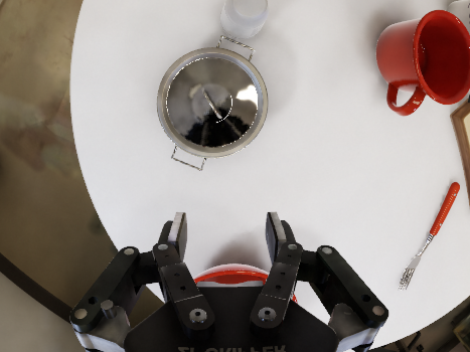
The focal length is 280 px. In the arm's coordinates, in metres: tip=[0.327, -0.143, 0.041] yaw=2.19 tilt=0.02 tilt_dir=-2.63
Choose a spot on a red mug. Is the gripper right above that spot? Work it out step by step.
Red mug: pixel (441, 69)
Spot straight below the gripper: (224, 166)
Error right in the picture ≈ 0.244 m
Error up in the picture ≈ 0.126 m
Picture right, in the arm's axes = (cos(yaw), sin(yaw)) = (cos(2.19), sin(2.19)) = (-0.580, 0.814)
Picture up, in the arm's axes = (-sin(yaw), cos(yaw)) = (-0.814, -0.580)
Move = error right × picture right + error up × picture up = 0.244 × (-0.580, 0.814) + 0.126 × (-0.814, -0.580) = (-0.244, 0.126) m
Goal = tip + move = (0.327, -0.143) + (-0.244, 0.126) = (0.083, -0.017) m
Length of the move = √((-0.244)² + 0.126²) = 0.275 m
Lined up (within 0.02 m)? 0.275 ≥ 0.02, so no
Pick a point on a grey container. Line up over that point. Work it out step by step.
Grey container: pixel (237, 12)
Spot straight below the gripper: (224, 166)
Error right in the picture ≈ 0.008 m
Error up in the picture ≈ 0.148 m
Picture right, in the arm's axes = (cos(yaw), sin(yaw)) = (cos(2.19), sin(2.19)) = (-0.580, 0.814)
Picture up, in the arm's axes = (-sin(yaw), cos(yaw)) = (-0.814, -0.580)
Move = error right × picture right + error up × picture up = 0.008 × (-0.580, 0.814) + 0.148 × (-0.814, -0.580) = (-0.125, -0.079) m
Goal = tip + move = (0.327, -0.143) + (-0.125, -0.079) = (0.202, -0.222) m
Length of the move = √((-0.125)² + (-0.079)²) = 0.148 m
Lined up before moving (within 0.02 m)? 0.148 ≥ 0.02, so no
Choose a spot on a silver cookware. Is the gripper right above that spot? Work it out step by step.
Silver cookware: pixel (217, 113)
Spot straight below the gripper: (224, 166)
Error right in the picture ≈ -0.007 m
Error up in the picture ≈ 0.065 m
Picture right, in the arm's axes = (cos(yaw), sin(yaw)) = (cos(2.19), sin(2.19)) = (-0.580, 0.814)
Picture up, in the arm's axes = (-sin(yaw), cos(yaw)) = (-0.814, -0.580)
Move = error right × picture right + error up × picture up = -0.007 × (-0.580, 0.814) + 0.065 × (-0.814, -0.580) = (-0.049, -0.043) m
Goal = tip + move = (0.327, -0.143) + (-0.049, -0.043) = (0.278, -0.186) m
Length of the move = √((-0.049)² + (-0.043)²) = 0.065 m
Lined up (within 0.02 m)? 0.065 ≥ 0.02, so no
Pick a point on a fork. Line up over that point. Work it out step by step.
Fork: pixel (439, 217)
Spot straight below the gripper: (224, 166)
Error right in the picture ≈ 0.320 m
Error up in the picture ≈ -0.078 m
Picture right, in the arm's axes = (cos(yaw), sin(yaw)) = (cos(2.19), sin(2.19)) = (-0.580, 0.814)
Picture up, in the arm's axes = (-sin(yaw), cos(yaw)) = (-0.814, -0.580)
Move = error right × picture right + error up × picture up = 0.320 × (-0.580, 0.814) + (-0.078) × (-0.814, -0.580) = (-0.122, 0.306) m
Goal = tip + move = (0.327, -0.143) + (-0.122, 0.306) = (0.205, 0.163) m
Length of the move = √((-0.122)² + 0.306²) = 0.329 m
Lined up before moving (within 0.02 m)? 0.329 ≥ 0.02, so no
